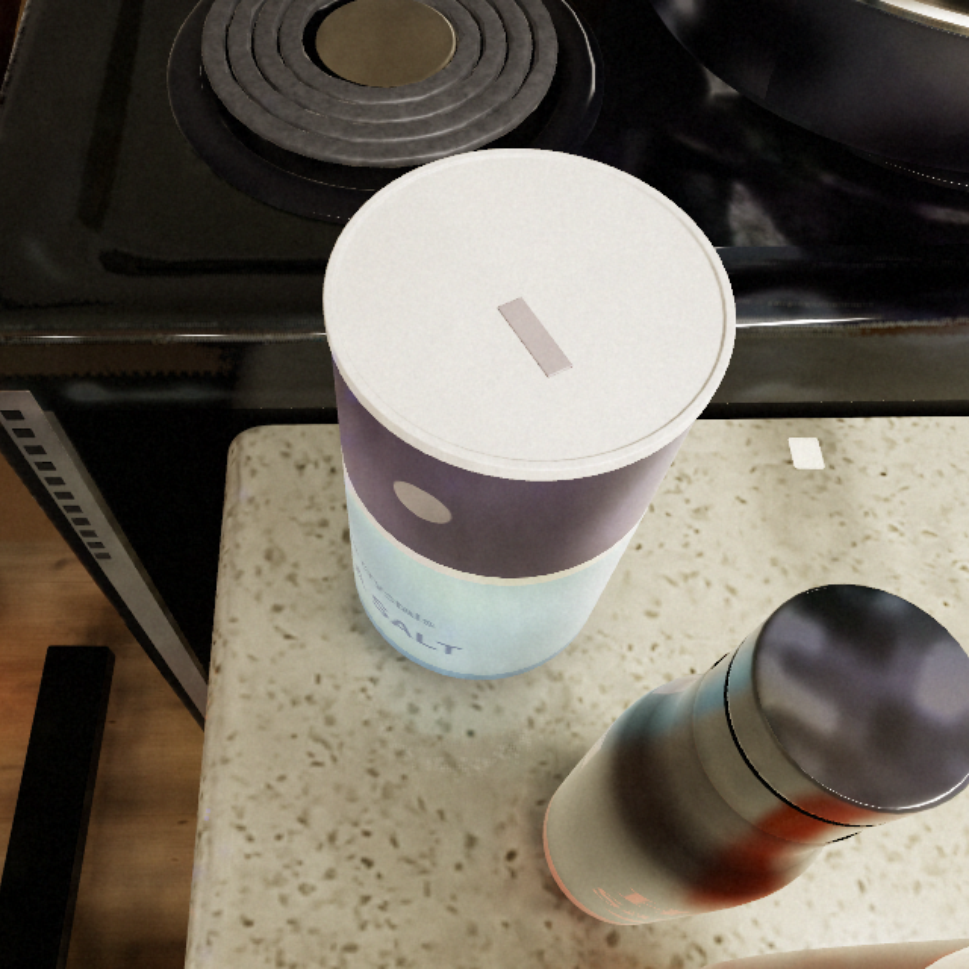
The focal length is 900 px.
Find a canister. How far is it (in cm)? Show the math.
Pixel: (492, 370)
Endpoints: (322, 306), (655, 493)
Size in the image = √((655 − 322)² + (493 − 306)²) = 382 px
Actual size ≈ 8.2 cm
Distance = focal length × actual size / size in the image = 900 × 8.2 / 382 = 19.3 cm
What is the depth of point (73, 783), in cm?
100.9
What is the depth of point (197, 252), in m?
0.320
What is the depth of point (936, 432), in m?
0.339
